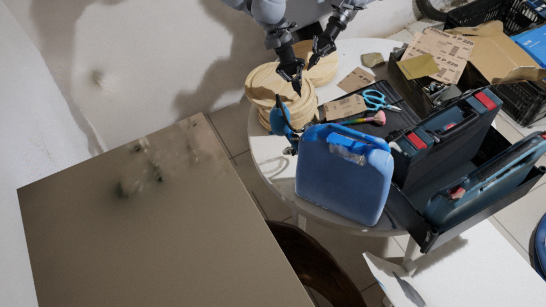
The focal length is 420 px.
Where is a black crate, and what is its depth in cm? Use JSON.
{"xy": [510, 106], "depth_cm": 227.2}
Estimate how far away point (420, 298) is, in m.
1.247
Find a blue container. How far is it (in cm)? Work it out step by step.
Pixel: (345, 175)
Edge pixels: (297, 157), (389, 186)
Size in the image = √((389 - 297)² + (186 - 157)²) = 96 px
True size ≈ 25.1 cm
Distance = focal length × true size / size in the image = 420 × 25.1 / 96 = 109.8 cm
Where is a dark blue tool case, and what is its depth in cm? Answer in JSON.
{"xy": [478, 110], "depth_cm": 110.1}
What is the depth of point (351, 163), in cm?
102.6
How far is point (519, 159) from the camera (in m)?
0.982
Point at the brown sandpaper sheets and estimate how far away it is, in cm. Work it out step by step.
Pixel: (452, 63)
Edge pixels: (416, 42), (465, 65)
Size in the image = √((465 - 416)² + (65 - 42)²) = 54 px
True size ≈ 18.9 cm
Distance = focal length × true size / size in the image = 420 × 18.9 / 54 = 147.0 cm
